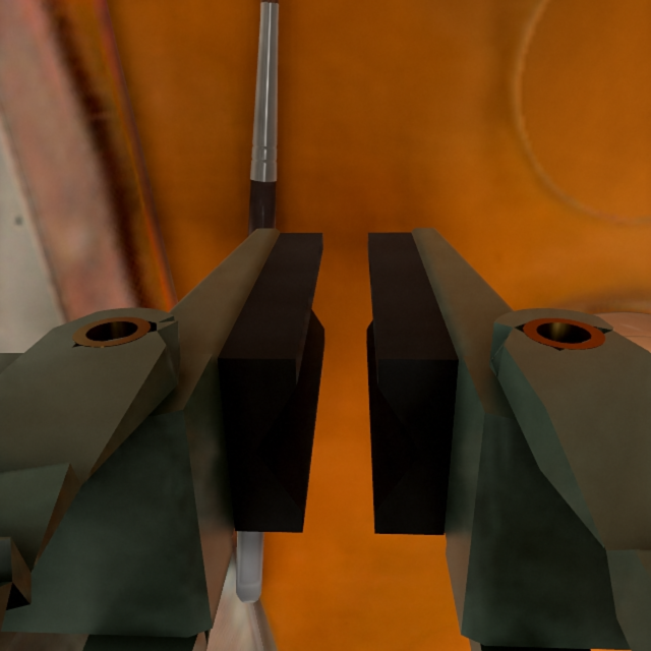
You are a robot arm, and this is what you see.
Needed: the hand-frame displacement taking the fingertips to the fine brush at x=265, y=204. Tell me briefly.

19 mm left, 8 mm up and 38 mm forward, gripper frame.

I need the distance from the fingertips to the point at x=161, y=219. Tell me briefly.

Around 66 mm to the point at x=161, y=219.

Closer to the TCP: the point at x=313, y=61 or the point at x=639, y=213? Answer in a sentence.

The point at x=313, y=61 is nearest.

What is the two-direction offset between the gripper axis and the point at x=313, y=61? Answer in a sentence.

Aligning the claw with the point at x=313, y=61 in the gripper's frame takes 8 mm left and 39 mm up.

